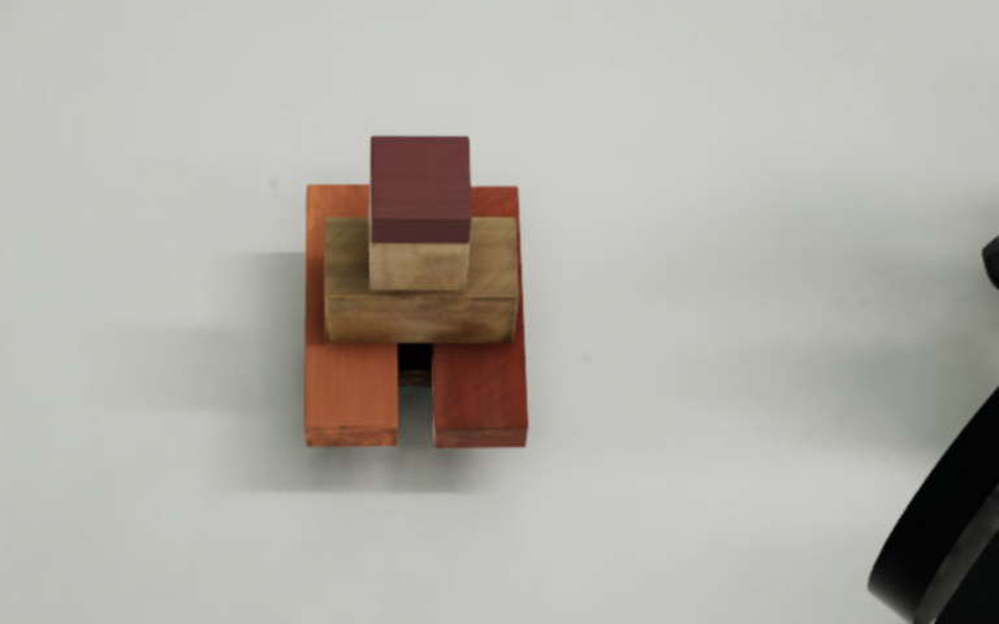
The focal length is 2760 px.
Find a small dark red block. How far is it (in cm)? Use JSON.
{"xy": [414, 196], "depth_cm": 80.4}
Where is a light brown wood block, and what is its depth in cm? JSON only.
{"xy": [458, 321], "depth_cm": 85.2}
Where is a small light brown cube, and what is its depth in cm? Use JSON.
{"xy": [416, 267], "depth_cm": 82.7}
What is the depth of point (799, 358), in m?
0.920
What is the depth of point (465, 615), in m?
0.868
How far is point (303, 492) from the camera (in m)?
0.887
